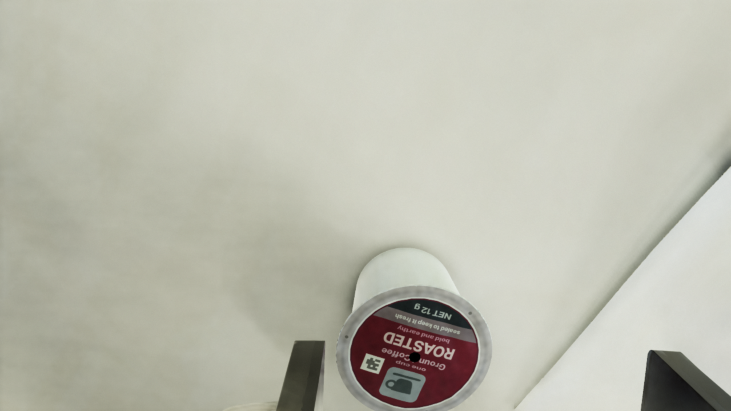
What is the Euclidean distance between the white coffee pod at x=430, y=359 and point x=525, y=303? Around 63 mm
Compared with the white coffee pod at x=430, y=359, is point x=525, y=303 farther from the camera? Yes
How far from the camera would you say point x=219, y=39 is? Around 217 mm
How far away from the viewer does point x=638, y=249 sit? Around 250 mm
How far does the camera sit from point x=136, y=1? Around 212 mm
Tell me how far into the scene point x=642, y=133 sits, measured from the camera. Around 233 mm
From where this photo was taken, how far away is point x=228, y=76? Around 222 mm
From this vantage point, how far off is point x=144, y=386? Around 267 mm
